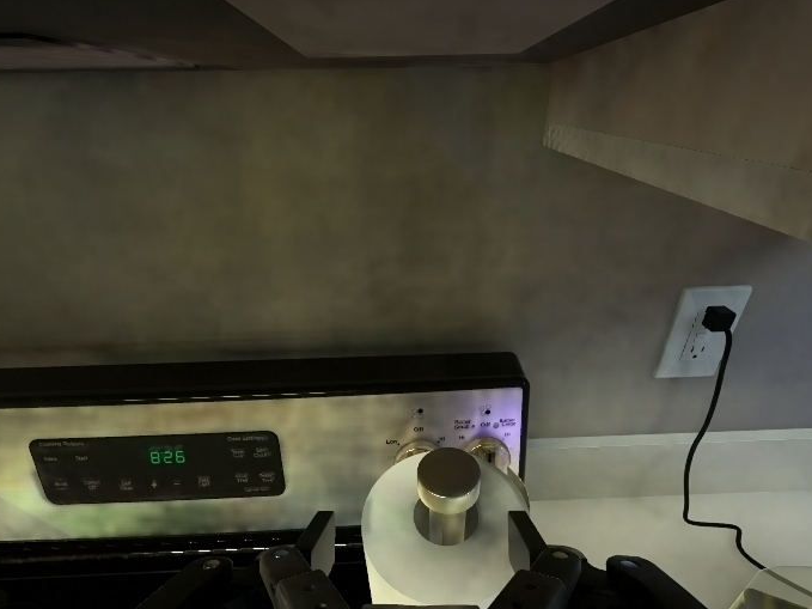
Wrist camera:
<question>The paper towel roll at (444, 477) sits on which side of the fingers, left or right?</question>
<answer>Right</answer>
<question>If you want to line up with the surface at (561, 196), is it a left or a right move?</question>
<answer>Right</answer>
<question>How far back from the lens is the paper towel roll at (444, 477) (m)?</question>
<answer>0.215 metres</answer>
<question>tell me up or down in the wrist image to point at the paper towel roll at (444, 477)</question>
<answer>Up</answer>
<question>In the wrist cam view, is the surface at (517, 142) up or down from where the gripper points, and by how much (m)?</question>
<answer>0.274 metres up</answer>
